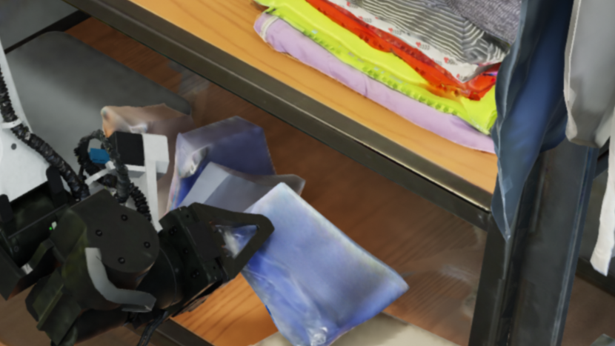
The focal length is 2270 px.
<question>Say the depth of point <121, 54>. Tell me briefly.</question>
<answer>Roughly 2.29m from the viewpoint.</answer>
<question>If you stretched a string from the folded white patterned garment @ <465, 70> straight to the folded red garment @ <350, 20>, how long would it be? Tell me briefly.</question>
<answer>Roughly 0.11m in a straight line.</answer>
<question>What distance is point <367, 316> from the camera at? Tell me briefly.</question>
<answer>Looks like 1.85m.</answer>
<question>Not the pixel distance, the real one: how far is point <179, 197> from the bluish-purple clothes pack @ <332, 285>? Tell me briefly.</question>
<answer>About 0.21m, straight-line.</answer>
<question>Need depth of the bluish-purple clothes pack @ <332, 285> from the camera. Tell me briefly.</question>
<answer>Estimated at 1.82m.</answer>
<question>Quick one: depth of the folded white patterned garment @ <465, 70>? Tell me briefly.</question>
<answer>Roughly 1.69m from the viewpoint.</answer>
